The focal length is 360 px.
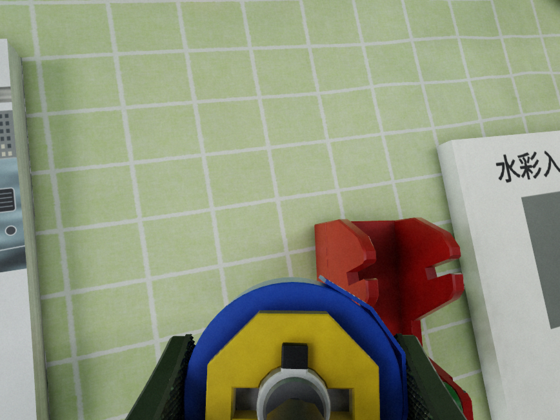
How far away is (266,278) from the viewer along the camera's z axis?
25.1 cm

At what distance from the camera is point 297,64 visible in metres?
0.27

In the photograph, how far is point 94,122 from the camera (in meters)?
0.24

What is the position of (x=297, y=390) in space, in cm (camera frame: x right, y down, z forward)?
(0.4, 4.5, 9.1)

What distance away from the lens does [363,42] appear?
28.8 cm

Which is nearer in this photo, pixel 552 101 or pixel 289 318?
pixel 289 318

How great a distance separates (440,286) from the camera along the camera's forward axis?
0.663 ft

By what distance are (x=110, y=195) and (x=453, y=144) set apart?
0.26 m

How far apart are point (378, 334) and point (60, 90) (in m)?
0.25

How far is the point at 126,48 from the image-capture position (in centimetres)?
24.6

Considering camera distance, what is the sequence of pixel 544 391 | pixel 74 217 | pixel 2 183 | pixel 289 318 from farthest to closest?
pixel 544 391 > pixel 74 217 > pixel 2 183 > pixel 289 318

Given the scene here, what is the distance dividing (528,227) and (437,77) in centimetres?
14.5

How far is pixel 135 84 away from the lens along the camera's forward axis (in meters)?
0.24

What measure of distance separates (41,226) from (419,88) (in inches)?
11.72

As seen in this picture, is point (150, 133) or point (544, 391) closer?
point (150, 133)

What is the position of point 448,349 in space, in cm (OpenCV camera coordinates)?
(12.9, 10.7, 27.5)

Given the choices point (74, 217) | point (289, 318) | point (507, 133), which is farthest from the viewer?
point (507, 133)

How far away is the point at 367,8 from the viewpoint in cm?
29.2

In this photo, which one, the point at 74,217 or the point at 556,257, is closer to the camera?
the point at 74,217

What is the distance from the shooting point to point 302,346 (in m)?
0.09

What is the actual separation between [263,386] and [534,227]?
286 millimetres

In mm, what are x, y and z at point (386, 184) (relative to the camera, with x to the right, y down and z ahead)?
(85, -21, 279)

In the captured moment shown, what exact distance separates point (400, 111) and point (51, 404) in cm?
31.4
